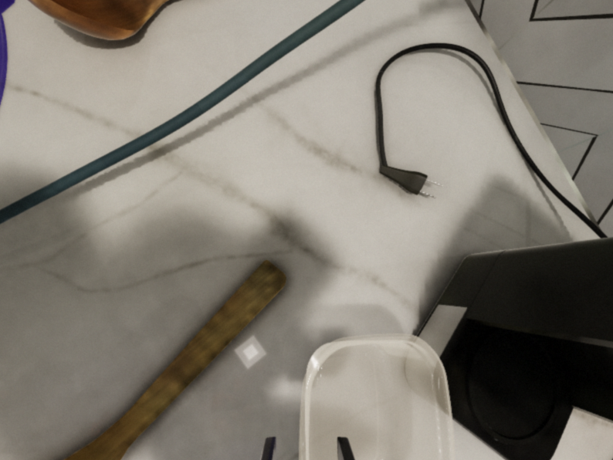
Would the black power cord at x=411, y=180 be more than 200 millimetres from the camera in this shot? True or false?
True.
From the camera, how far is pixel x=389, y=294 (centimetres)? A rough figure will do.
About 27 centimetres from the camera.
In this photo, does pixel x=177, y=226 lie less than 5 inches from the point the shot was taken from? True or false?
False.
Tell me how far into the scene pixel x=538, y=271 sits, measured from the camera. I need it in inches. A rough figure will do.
8 inches, roughly.
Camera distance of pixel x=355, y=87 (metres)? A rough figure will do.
About 0.30 metres from the camera.
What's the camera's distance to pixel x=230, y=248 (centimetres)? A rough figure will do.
Depth: 24 centimetres.
